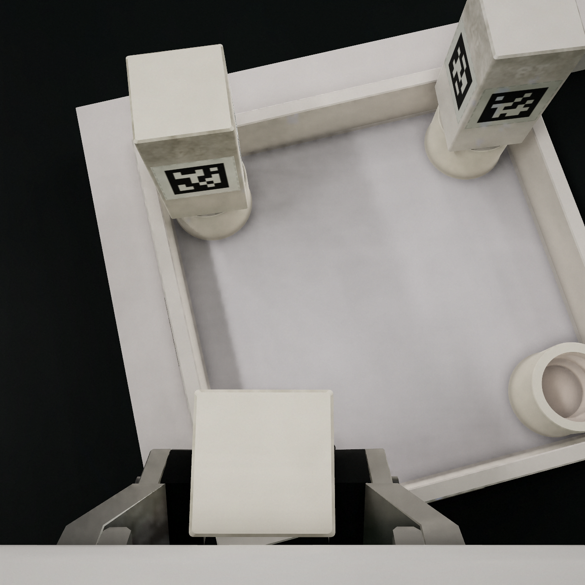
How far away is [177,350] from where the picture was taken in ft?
0.791

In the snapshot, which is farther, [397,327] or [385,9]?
[385,9]

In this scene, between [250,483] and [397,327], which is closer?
[250,483]

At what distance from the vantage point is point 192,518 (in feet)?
0.442

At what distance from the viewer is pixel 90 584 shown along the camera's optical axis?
10.9cm

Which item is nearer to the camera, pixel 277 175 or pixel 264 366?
pixel 264 366

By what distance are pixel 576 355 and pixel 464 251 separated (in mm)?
61

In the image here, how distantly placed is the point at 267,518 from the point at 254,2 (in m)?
0.260

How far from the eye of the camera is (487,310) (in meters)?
0.270

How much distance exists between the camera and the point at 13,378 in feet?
0.888

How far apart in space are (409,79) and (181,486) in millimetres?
191

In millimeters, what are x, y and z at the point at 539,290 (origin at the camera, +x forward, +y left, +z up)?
(272, -102, 1)

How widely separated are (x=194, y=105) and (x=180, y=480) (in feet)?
0.357

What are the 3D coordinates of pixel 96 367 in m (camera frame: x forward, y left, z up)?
(0.272, 0.081, -0.031)

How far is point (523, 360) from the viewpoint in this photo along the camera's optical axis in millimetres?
264

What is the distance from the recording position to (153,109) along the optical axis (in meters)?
0.196

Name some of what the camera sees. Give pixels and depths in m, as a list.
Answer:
- white rectangular block (524, 69): 0.209 m

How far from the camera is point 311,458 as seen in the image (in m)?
0.138
